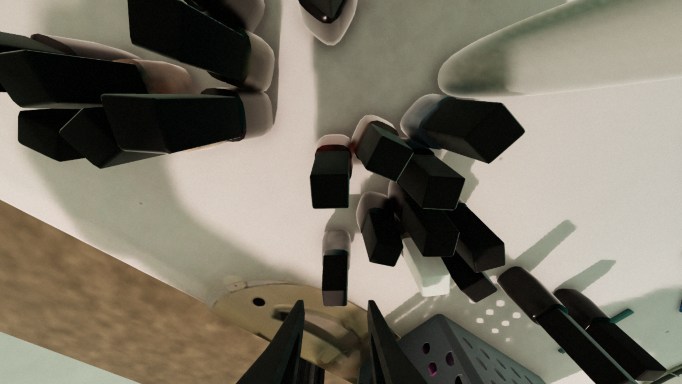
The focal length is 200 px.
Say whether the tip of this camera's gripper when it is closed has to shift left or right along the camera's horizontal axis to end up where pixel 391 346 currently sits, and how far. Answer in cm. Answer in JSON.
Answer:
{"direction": "right", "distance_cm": 2.4}

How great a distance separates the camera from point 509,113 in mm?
71

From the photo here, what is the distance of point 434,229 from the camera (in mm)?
101

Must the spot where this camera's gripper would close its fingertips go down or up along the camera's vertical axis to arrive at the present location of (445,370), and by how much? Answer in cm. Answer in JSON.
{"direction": "down", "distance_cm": 9.8}

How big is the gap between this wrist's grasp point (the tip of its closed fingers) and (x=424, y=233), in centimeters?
6.6

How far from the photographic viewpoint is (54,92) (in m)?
0.071

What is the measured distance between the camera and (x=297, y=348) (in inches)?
3.97

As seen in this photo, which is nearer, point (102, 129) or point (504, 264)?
point (102, 129)

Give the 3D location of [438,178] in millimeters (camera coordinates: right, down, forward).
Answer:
(43, -6, 87)

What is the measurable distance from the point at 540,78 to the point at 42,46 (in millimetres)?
204

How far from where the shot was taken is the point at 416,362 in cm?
21.2

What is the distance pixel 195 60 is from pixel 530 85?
0.121 meters

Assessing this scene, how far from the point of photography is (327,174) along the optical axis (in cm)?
8.3

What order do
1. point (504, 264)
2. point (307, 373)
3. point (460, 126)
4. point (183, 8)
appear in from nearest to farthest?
point (183, 8)
point (460, 126)
point (504, 264)
point (307, 373)

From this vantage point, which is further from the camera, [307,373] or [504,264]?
[307,373]

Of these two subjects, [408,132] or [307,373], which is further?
[307,373]

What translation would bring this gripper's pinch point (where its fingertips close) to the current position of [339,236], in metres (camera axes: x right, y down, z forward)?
(0.002, -0.030, 0.054)

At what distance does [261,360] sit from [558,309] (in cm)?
22.1

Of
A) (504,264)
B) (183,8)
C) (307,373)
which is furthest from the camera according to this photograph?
(307,373)

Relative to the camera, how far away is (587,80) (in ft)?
0.197

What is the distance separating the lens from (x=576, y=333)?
0.145 meters

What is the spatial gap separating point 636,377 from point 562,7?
0.904 ft

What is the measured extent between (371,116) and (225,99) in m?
0.081

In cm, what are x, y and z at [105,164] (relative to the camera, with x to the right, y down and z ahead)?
(-8.9, -1.1, 7.6)

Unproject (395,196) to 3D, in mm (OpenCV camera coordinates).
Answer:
(39, 3, 145)

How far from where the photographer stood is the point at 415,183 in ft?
0.333

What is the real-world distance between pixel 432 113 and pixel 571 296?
25.3 centimetres
